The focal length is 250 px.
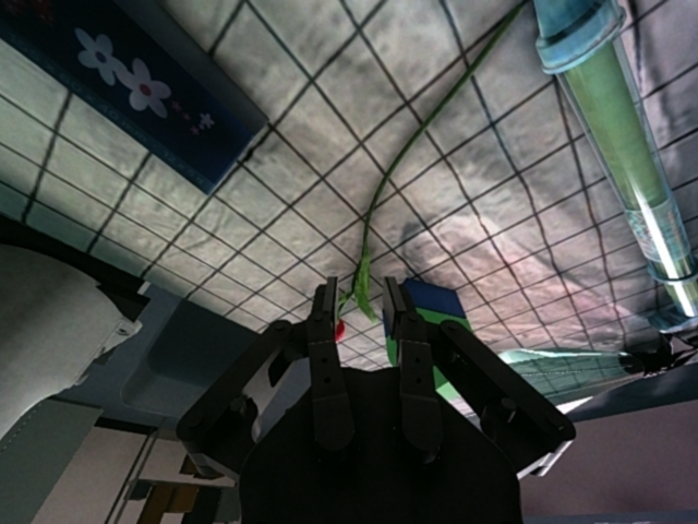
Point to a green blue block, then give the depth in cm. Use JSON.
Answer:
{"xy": [419, 292], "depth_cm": 25.9}

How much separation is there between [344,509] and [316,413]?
2.4cm

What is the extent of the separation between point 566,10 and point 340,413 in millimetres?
195

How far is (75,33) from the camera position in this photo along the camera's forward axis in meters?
0.110

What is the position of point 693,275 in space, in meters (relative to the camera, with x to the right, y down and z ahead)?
(0.304, 0.013, 0.228)

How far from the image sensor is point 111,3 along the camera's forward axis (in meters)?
0.104

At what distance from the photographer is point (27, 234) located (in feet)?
0.782

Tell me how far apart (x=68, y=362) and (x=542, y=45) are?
441mm

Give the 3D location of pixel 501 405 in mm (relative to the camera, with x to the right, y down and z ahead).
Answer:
(55, 52, 92)

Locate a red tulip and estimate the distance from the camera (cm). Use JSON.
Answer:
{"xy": [361, 301], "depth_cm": 26.4}

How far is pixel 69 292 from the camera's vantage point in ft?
0.800

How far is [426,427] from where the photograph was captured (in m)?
0.077

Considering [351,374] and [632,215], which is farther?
[632,215]

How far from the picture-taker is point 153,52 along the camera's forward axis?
0.377 feet

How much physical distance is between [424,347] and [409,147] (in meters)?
0.135

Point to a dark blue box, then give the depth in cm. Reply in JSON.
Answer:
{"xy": [131, 58], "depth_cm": 11.6}

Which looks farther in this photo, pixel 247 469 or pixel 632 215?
pixel 632 215

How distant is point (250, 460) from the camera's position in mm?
76

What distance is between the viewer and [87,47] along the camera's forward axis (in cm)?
11.4

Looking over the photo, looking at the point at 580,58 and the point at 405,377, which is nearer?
the point at 405,377
